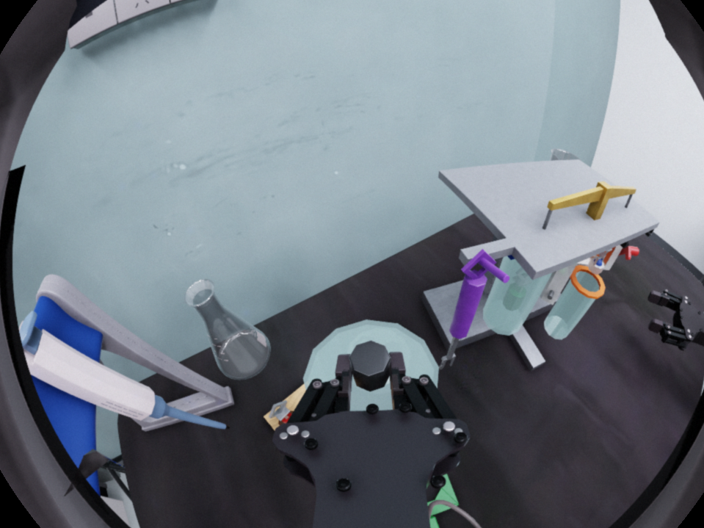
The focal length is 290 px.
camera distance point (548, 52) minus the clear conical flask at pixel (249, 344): 38.1 cm
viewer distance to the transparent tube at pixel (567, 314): 30.8 cm
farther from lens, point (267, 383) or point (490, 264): point (267, 383)
